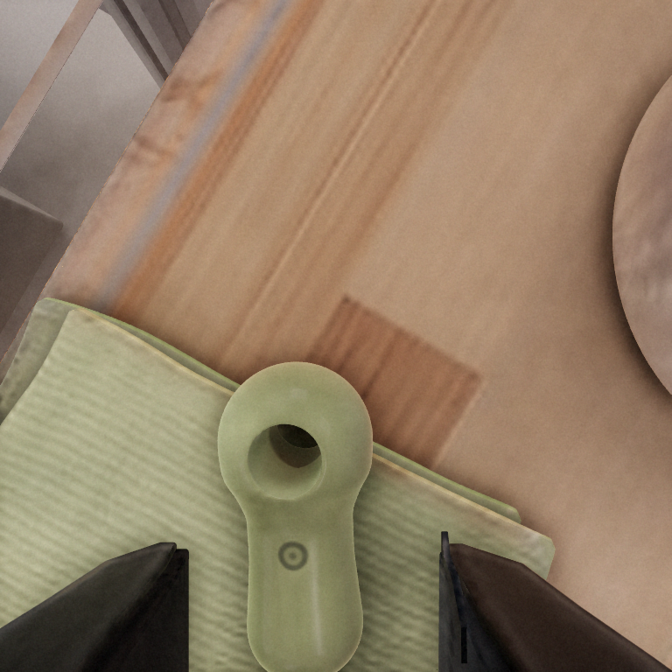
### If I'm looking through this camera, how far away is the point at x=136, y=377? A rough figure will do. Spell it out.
Eight centimetres.

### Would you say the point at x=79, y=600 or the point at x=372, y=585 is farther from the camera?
The point at x=372, y=585.

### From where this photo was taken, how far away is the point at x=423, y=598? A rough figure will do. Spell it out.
Eight centimetres.

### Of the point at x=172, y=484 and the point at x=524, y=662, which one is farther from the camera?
The point at x=172, y=484.

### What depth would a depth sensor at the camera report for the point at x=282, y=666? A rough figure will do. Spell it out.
Seven centimetres.

